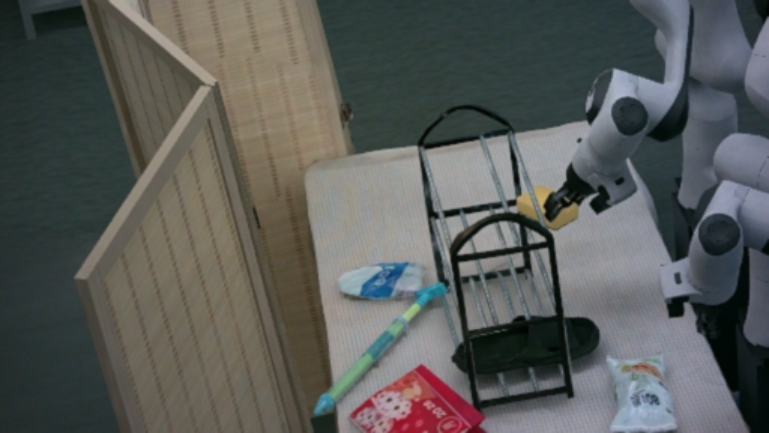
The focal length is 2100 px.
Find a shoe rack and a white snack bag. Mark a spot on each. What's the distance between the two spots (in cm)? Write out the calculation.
Shoe rack: pixel (509, 215), depth ≈ 361.3 cm
White snack bag: pixel (637, 399), depth ≈ 373.7 cm
Offset across the image ≈ 40.2 cm
Depth offset = 373.7 - 361.3 = 12.4 cm
Total distance = √(offset across the image² + depth offset²) = √(40.2² + 12.4²) = 42.1 cm
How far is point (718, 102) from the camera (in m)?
4.171
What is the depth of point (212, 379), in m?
2.920
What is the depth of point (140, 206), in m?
2.673
